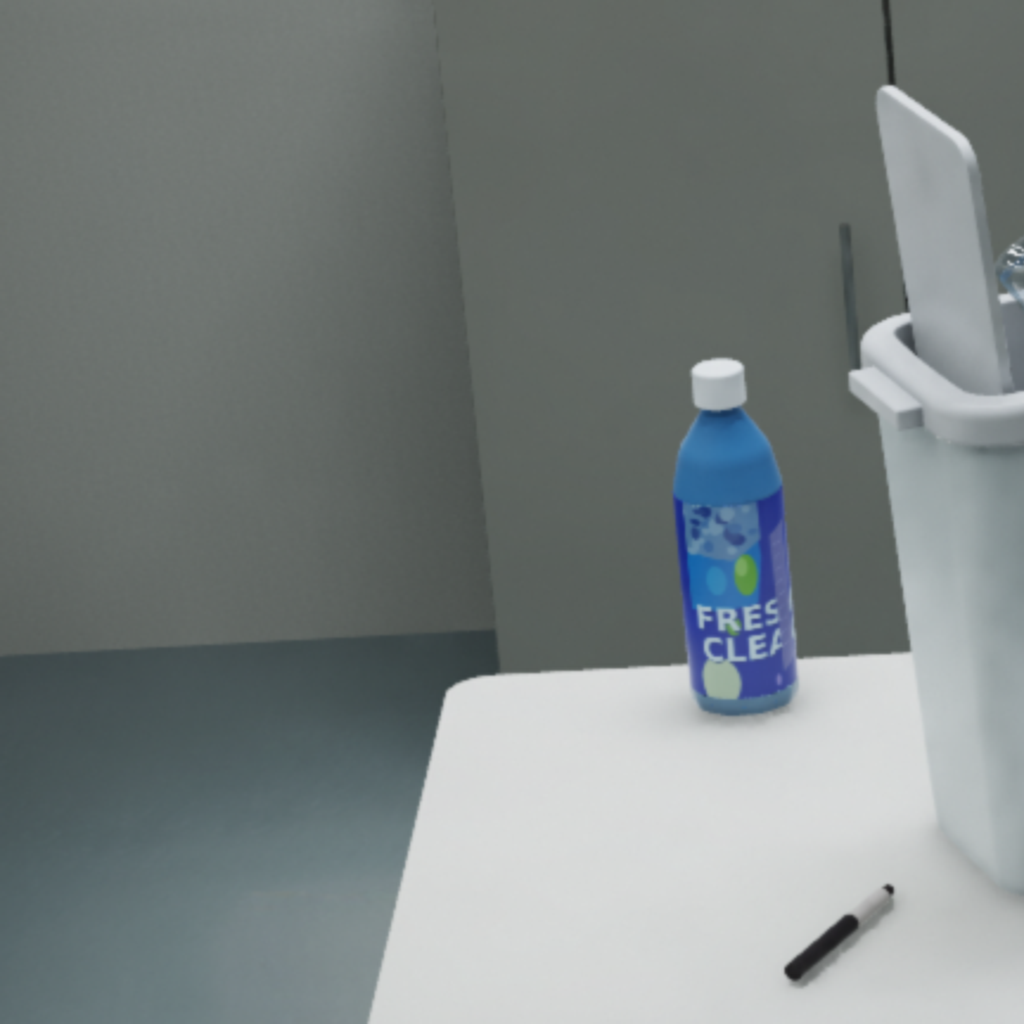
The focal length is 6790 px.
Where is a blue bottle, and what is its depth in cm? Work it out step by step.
Location: (754, 581)
Edge pixels: (721, 410), (746, 715)
Apparent size = √((746 - 721)² + (715 - 410)²) = 306 px
Actual size ≈ 20.7 cm
Depth = focal length × actual size / apparent size = 6790 × 20.7 / 306 = 459.3 cm
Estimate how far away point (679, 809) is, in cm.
434.6
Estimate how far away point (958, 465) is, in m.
4.073
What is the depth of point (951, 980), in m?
4.079
